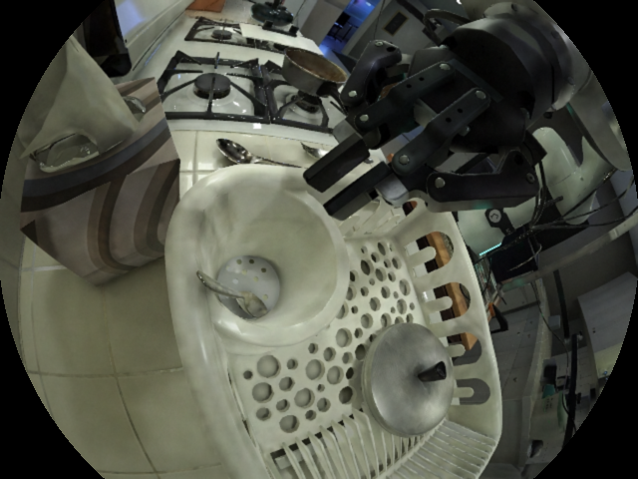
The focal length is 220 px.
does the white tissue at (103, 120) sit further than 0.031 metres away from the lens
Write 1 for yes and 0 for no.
1

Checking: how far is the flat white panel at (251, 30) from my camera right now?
0.466 metres

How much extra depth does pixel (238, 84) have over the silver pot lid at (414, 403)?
0.221 metres

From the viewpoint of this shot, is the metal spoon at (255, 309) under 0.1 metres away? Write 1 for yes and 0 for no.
0

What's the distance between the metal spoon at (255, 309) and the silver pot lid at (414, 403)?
0.205 metres

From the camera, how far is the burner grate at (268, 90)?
0.388 metres

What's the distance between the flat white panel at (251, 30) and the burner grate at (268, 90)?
0.386 metres

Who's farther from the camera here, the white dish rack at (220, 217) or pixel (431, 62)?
the white dish rack at (220, 217)

